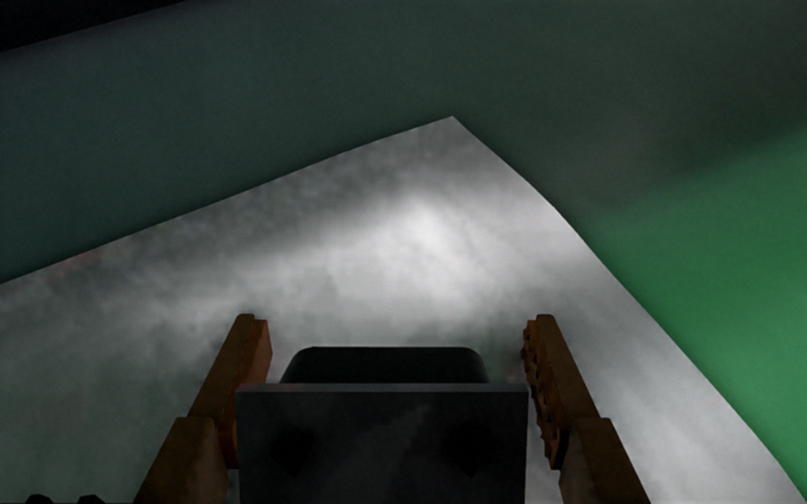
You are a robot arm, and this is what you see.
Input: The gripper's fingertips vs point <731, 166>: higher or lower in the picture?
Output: lower
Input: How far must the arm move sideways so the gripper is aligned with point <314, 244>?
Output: left: 0.024 m
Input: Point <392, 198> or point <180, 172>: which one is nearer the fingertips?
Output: point <392, 198>
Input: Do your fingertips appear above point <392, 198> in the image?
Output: no
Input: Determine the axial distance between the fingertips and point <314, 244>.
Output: ~0.032 m
